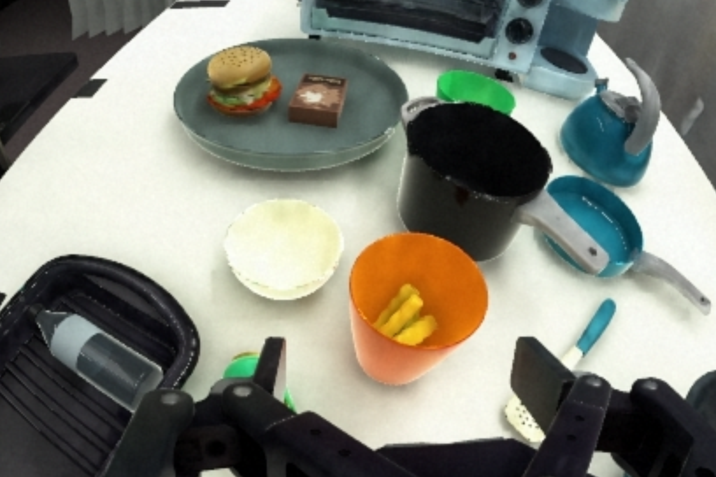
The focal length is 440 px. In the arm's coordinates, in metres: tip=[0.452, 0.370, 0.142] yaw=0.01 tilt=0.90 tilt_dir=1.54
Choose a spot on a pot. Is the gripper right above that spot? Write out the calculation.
Pot: at (451, 169)
Where the gripper would land: (359, 432)
Gap right in the image ≈ 0.095 m
Gap up in the image ≈ 0.240 m
Image right, in the arm's axes = (cos(yaw), sin(yaw)) = (cos(0.01), sin(0.01)) = (1.000, 0.010)
Image up, in the arm's axes = (-sin(yaw), cos(yaw)) = (-0.010, 1.000)
Move = gap right × image right + gap up × image up = 0.095 × (1.000, 0.010) + 0.240 × (-0.010, 1.000) = (0.093, 0.241) m
New position = tip + move = (0.452, 0.370) + (0.093, 0.241) = (0.545, 0.611) m
Length of the move = √(0.093² + 0.241²) = 0.258 m
Lined up (within 0.02 m)? 0.258 ≥ 0.02, so no
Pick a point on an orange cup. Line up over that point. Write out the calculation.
Orange cup: at (376, 284)
Where the gripper would land: (359, 432)
Gap right in the image ≈ 0.008 m
Gap up in the image ≈ 0.084 m
Image right, in the arm's axes = (cos(yaw), sin(yaw)) = (cos(0.01), sin(0.01)) = (1.000, 0.010)
Image up, in the arm's axes = (-sin(yaw), cos(yaw)) = (-0.010, 1.000)
Move = gap right × image right + gap up × image up = 0.008 × (1.000, 0.010) + 0.084 × (-0.010, 1.000) = (0.007, 0.084) m
New position = tip + move = (0.452, 0.370) + (0.007, 0.084) = (0.459, 0.454) m
Length of the move = √(0.007² + 0.084²) = 0.084 m
Lined up already (within 0.02 m)? 0.084 ≥ 0.02, so no
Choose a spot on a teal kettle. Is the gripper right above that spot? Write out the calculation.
Teal kettle: at (587, 128)
Where the gripper would land: (359, 432)
Gap right in the image ≈ 0.270 m
Gap up in the image ≈ 0.303 m
Image right, in the arm's axes = (cos(yaw), sin(yaw)) = (cos(0.01), sin(0.01)) = (1.000, 0.010)
Image up, in the arm's axes = (-sin(yaw), cos(yaw)) = (-0.010, 1.000)
Move = gap right × image right + gap up × image up = 0.270 × (1.000, 0.010) + 0.303 × (-0.010, 1.000) = (0.267, 0.306) m
New position = tip + move = (0.452, 0.370) + (0.267, 0.306) = (0.719, 0.676) m
Length of the move = √(0.267² + 0.306²) = 0.406 m
Lined up (within 0.02 m)? 0.406 ≥ 0.02, so no
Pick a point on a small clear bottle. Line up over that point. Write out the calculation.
Small clear bottle: at (113, 356)
Where the gripper would land: (359, 432)
Gap right in the image ≈ -0.151 m
Gap up in the image ≈ 0.023 m
Image right, in the arm's axes = (cos(yaw), sin(yaw)) = (cos(0.01), sin(0.01)) = (1.000, 0.010)
Image up, in the arm's axes = (-sin(yaw), cos(yaw)) = (-0.010, 1.000)
Move = gap right × image right + gap up × image up = -0.151 × (1.000, 0.010) + 0.023 × (-0.010, 1.000) = (-0.151, 0.021) m
New position = tip + move = (0.452, 0.370) + (-0.151, 0.021) = (0.301, 0.391) m
Length of the move = √((-0.151)² + 0.021²) = 0.152 m
Lined up already (within 0.02 m)? 0.152 ≥ 0.02, so no
